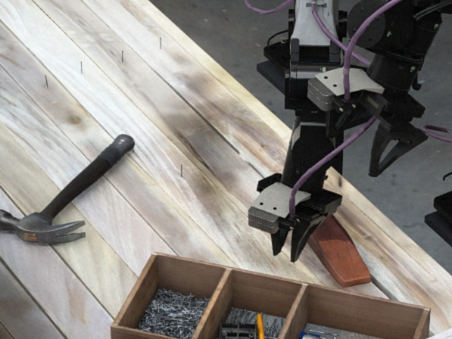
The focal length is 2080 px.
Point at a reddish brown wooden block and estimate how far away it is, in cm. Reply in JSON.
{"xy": [322, 241], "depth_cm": 288.3}
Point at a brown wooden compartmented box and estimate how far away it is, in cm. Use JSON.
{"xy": [356, 328], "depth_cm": 275.0}
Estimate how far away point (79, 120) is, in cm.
314.4
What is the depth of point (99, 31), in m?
3.344
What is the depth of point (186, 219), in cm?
295.4
